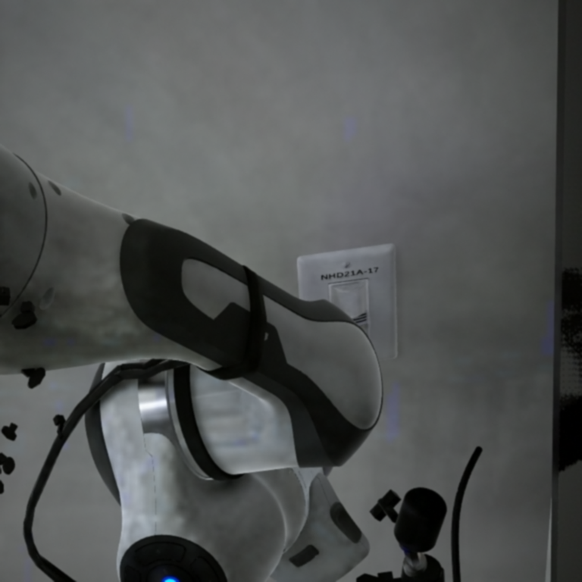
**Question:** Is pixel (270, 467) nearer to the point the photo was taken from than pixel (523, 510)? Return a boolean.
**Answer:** true

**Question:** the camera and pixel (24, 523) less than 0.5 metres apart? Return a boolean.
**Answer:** false

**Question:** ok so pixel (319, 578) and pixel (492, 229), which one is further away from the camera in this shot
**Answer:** pixel (492, 229)

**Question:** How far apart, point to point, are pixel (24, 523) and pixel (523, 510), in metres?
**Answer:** approx. 0.59 metres

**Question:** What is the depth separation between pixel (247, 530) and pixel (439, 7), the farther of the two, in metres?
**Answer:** approx. 0.19 metres

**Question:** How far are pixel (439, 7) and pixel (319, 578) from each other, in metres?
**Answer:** approx. 0.42 metres

